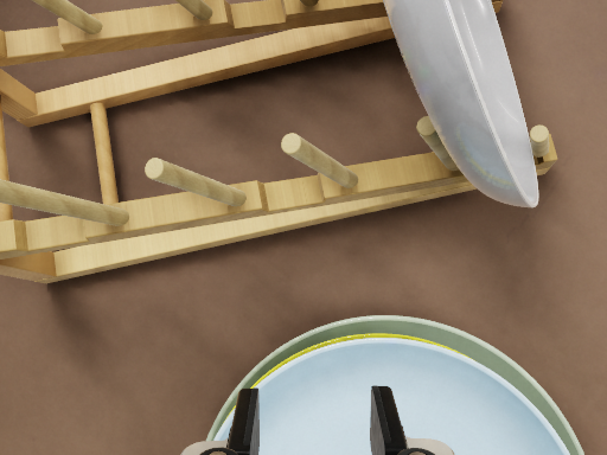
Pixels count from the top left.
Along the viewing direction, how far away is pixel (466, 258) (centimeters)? 36.2 cm
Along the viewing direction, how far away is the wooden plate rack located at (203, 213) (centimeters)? 31.4 cm
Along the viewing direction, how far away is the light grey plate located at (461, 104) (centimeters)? 21.4 cm
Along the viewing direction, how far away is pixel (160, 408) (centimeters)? 37.0 cm
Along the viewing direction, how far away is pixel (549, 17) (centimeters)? 38.1 cm
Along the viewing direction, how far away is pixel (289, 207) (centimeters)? 32.6 cm
